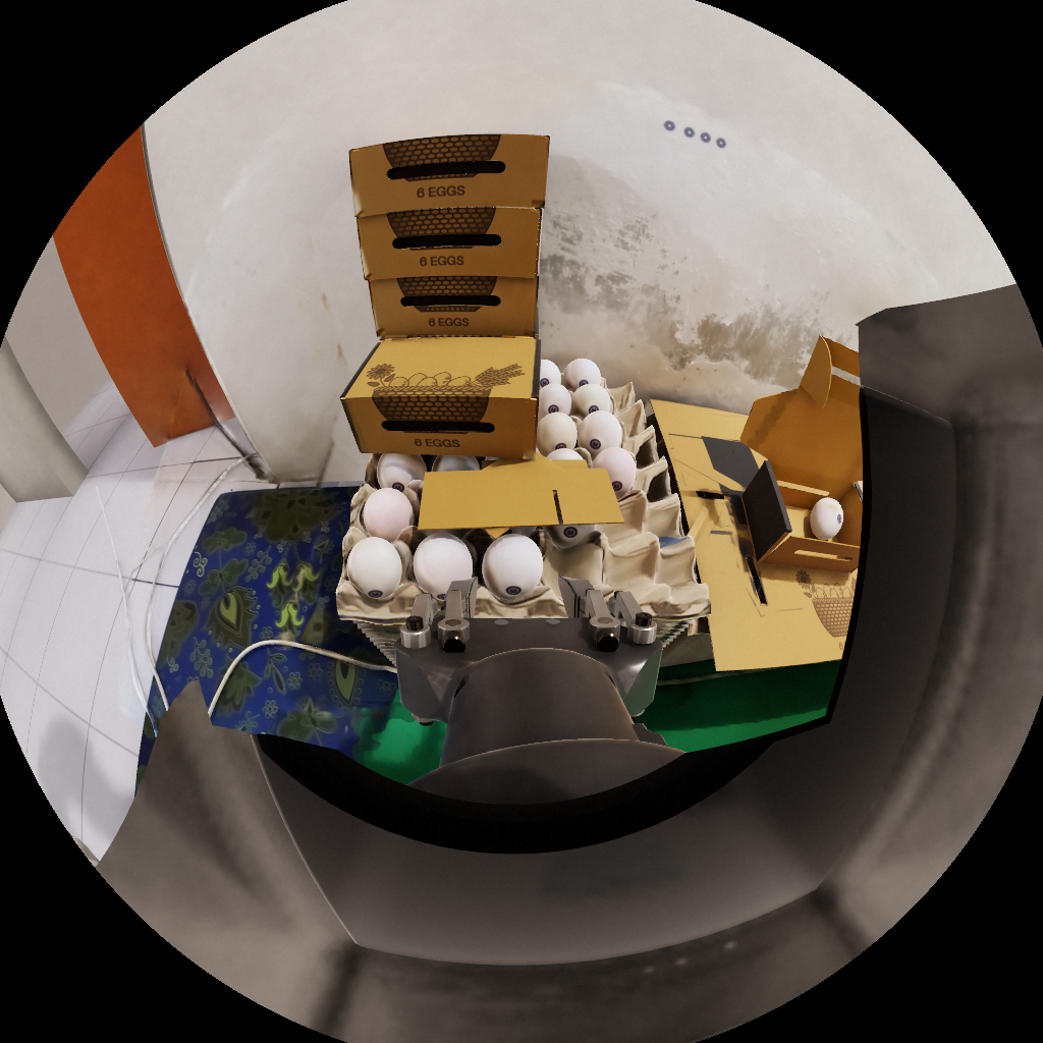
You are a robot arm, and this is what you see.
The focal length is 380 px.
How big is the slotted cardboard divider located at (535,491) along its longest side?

About 144 millimeters.

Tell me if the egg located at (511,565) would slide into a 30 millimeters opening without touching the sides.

No.

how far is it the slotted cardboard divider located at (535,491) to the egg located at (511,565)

About 60 millimeters.

